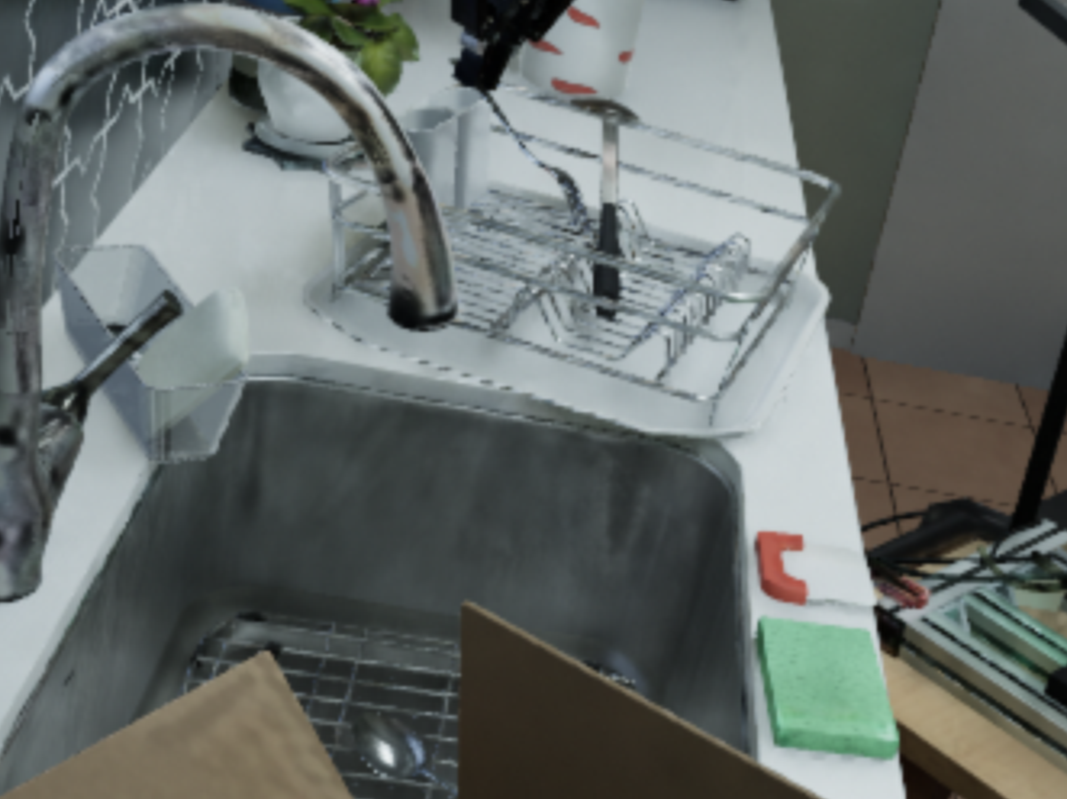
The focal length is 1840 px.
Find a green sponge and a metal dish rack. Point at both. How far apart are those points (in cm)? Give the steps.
Green sponge: pixel (836, 668), depth ≈ 118.1 cm
Metal dish rack: pixel (523, 301), depth ≈ 152.7 cm
Difference across the image ≈ 32.6 cm
Depth difference = 152.7 - 118.1 = 34.6 cm
Distance = sqrt(difference across the image^2 + depth difference^2) = sqrt(32.6^2 + 34.6^2) = 47.5 cm
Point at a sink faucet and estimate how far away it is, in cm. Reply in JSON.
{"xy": [40, 471], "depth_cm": 108.1}
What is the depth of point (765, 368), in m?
1.599
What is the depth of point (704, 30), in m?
2.616
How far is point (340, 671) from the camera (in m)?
1.477
